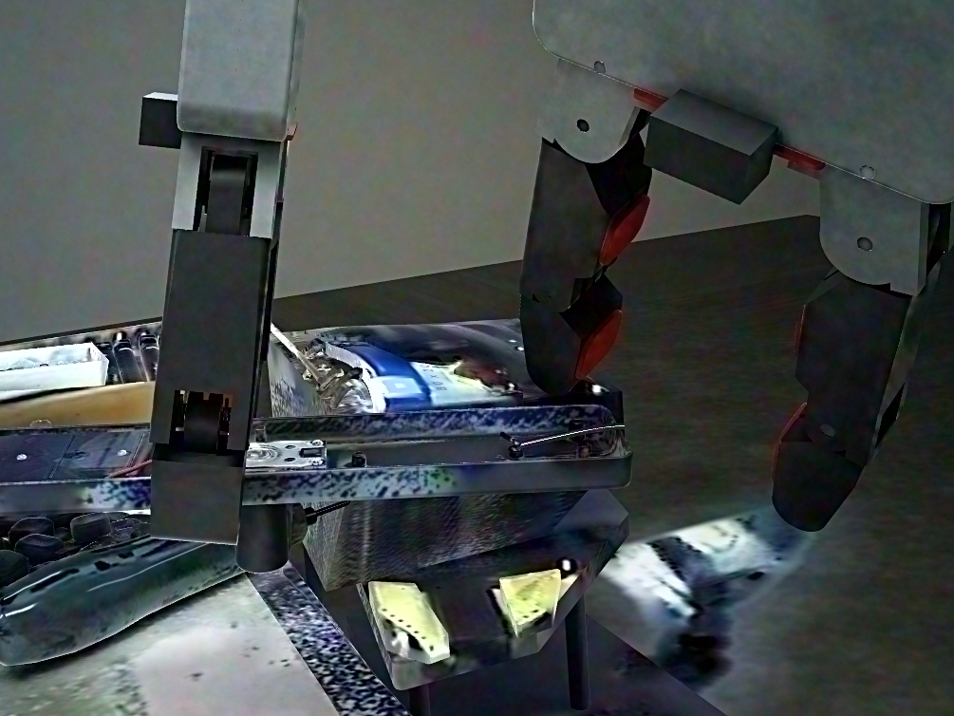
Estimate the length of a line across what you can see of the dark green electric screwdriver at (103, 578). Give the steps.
True size ≈ 5.1 cm
Edges: (90, 549), (125, 628)
Size in the image = √((125 − 90)² + (628 − 549)²) = 86 px
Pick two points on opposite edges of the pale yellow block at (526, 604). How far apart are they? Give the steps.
True size ≈ 5.6 cm
Edges: (506, 608), (558, 600)
Size in the image = √((558 − 506)² + (608 − 600)²) = 53 px
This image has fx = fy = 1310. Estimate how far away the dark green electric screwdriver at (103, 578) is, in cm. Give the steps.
Distance = focal length × true size / size in the image = 1310 × 5.1 / 86 = 77.7 cm
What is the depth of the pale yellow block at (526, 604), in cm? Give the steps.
Distance = focal length × true size / size in the image = 1310 × 5.6 / 53 = 138.4 cm
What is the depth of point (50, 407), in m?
1.011
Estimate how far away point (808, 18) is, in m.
0.446
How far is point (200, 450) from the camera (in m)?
0.555
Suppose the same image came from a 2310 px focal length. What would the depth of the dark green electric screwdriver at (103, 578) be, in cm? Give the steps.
Distance = focal length × true size / size in the image = 2310 × 5.1 / 86 = 137.0 cm
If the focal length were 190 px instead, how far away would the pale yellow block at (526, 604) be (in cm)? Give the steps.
Distance = focal length × true size / size in the image = 190 × 5.6 / 53 = 20.1 cm
